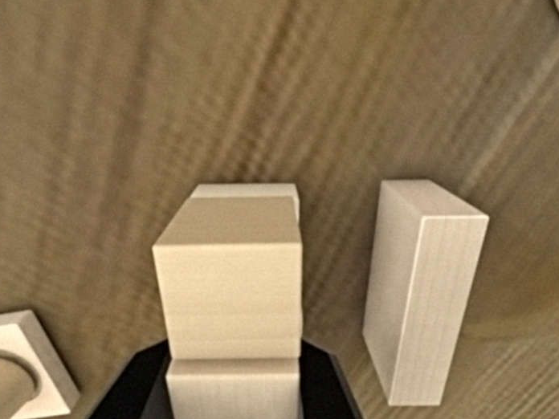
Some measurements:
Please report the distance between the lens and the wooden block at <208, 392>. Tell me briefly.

About 0.068 metres.

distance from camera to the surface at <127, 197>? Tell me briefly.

That's 0.101 metres.

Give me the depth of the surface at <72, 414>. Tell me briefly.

I'd estimate 0.136 metres.

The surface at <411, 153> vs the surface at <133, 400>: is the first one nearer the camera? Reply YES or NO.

NO

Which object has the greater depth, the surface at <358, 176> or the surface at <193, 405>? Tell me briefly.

I'd go with the surface at <358, 176>.

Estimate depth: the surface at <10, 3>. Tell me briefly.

Close to 0.081 metres.

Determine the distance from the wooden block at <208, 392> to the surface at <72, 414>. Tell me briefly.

The distance is about 0.111 metres.

